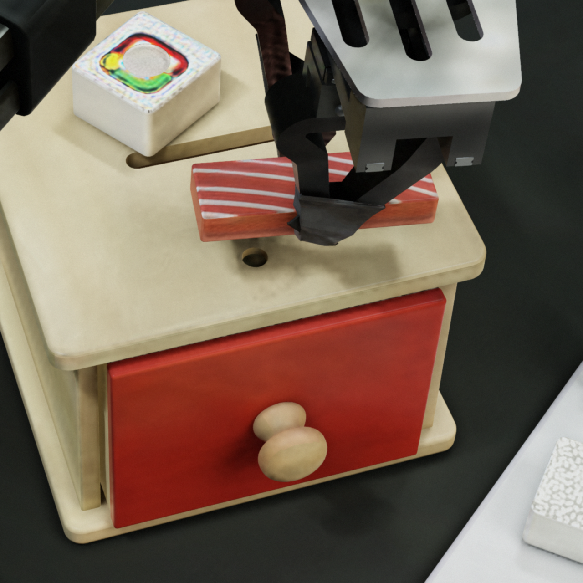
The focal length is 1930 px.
Q1. Let me know the depth of pixel (385, 360).
A: 0.650 m
B: 1.398 m
A1. A

Q2. How much distance separates the camera from the white sushi slice at pixel (143, 86)?
A: 0.426 m
B: 0.280 m
C: 0.646 m
A2. C

Q3. Depth estimate for pixel (287, 439), please.
A: 1.311 m
B: 0.636 m
A3. B

Q4. How far is the white sushi slice at pixel (143, 86) located from pixel (287, 439)?
A: 0.087 m
B: 0.127 m
A4. B

Q5. What distance separates pixel (217, 389) from the camera?
A: 0.367 m
B: 1.874 m
C: 0.632 m
D: 1.088 m
A5. C

Q6. What distance separates pixel (343, 464) from the camera?
A: 1.407 m
B: 0.691 m
C: 0.167 m
D: 0.340 m
A6. B

